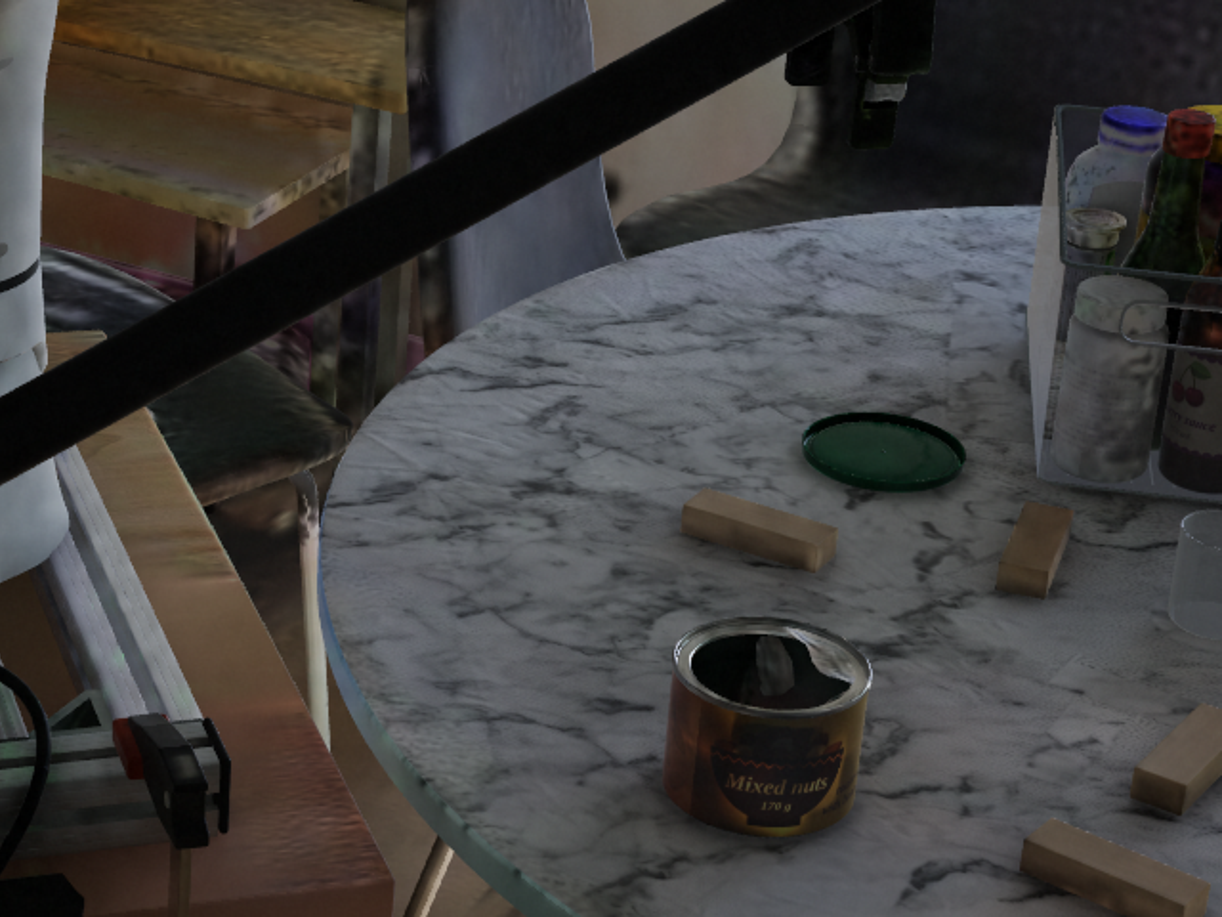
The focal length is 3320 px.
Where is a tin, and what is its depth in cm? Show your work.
Pixel: (737, 763)
Edges: (668, 718), (862, 735)
Span in the image = sqrt((862 - 668)^2 + (735 - 718)^2) = 195 px
True span ≈ 8.3 cm
Depth = focal length * true span / span in the image = 3320 * 8.3 / 195 = 141.3 cm
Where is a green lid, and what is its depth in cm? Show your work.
Pixel: (867, 457)
Edges: (801, 452), (965, 452)
Span in the image = 965 - 801 = 164 px
True span ≈ 9.0 cm
Depth = focal length * true span / span in the image = 3320 * 9.0 / 164 = 182.2 cm
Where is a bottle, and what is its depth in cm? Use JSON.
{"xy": [1180, 146], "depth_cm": 171.4}
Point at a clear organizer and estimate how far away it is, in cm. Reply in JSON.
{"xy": [1173, 400], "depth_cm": 170.7}
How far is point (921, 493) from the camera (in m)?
1.721
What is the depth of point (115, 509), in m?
1.709
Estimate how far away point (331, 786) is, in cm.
147.6
